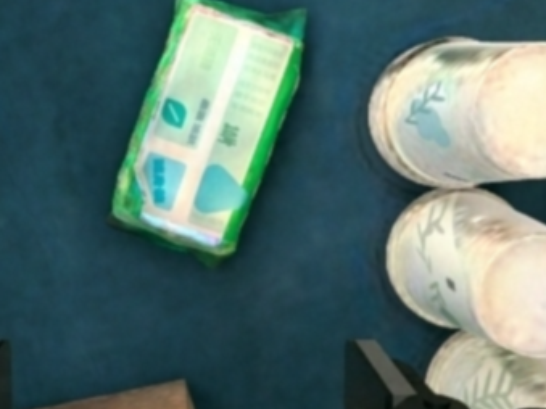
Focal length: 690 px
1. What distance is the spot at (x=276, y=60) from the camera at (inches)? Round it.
From where the picture was taken, the spot at (x=276, y=60) is about 13 inches away.
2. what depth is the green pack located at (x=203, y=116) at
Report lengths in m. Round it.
The green pack located at (x=203, y=116) has a depth from the camera of 0.34 metres.
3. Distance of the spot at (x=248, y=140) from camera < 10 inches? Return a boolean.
false
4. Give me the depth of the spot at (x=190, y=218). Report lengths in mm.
The depth of the spot at (x=190, y=218) is 340 millimetres.
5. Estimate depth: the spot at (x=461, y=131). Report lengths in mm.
The depth of the spot at (x=461, y=131) is 286 millimetres.
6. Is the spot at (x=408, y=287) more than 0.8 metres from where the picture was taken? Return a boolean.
false
